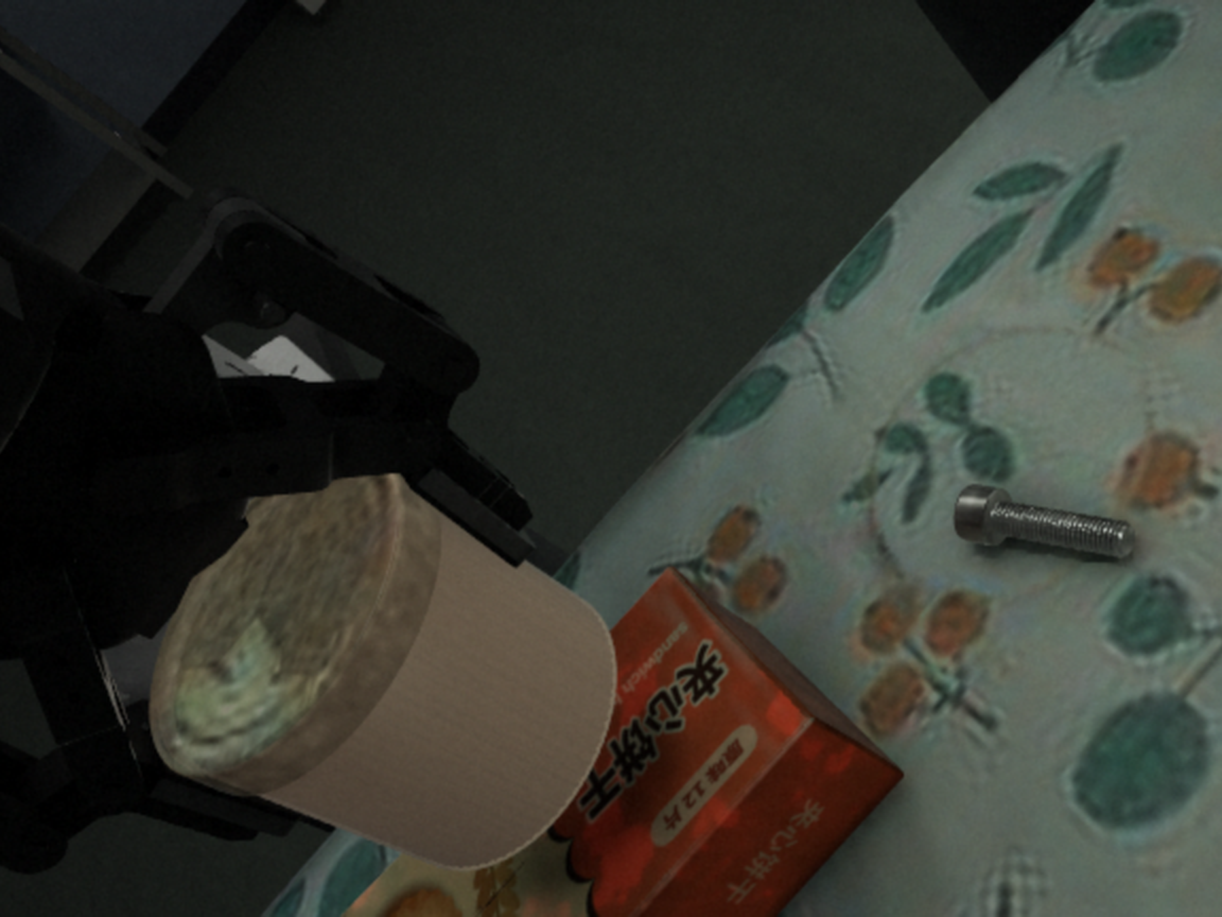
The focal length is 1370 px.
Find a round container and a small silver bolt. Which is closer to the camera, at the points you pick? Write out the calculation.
Round container: pixel (440, 763), depth ≈ 29.9 cm
Small silver bolt: pixel (987, 518), depth ≈ 38.5 cm
Depths: 29.9 < 38.5
Answer: round container
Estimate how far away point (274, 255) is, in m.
0.260
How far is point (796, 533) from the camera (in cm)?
44.9
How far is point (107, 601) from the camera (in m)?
0.274
